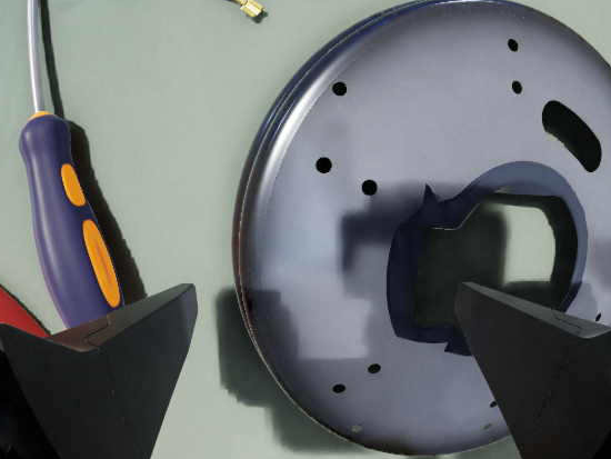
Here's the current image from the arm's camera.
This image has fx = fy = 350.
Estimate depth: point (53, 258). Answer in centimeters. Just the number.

11.9

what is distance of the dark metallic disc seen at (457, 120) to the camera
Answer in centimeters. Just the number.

11.5

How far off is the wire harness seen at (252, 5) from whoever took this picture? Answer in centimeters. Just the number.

12.7

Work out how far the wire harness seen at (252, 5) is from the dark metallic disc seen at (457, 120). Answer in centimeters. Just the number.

9.6

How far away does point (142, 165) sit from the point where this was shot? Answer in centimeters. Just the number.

14.5

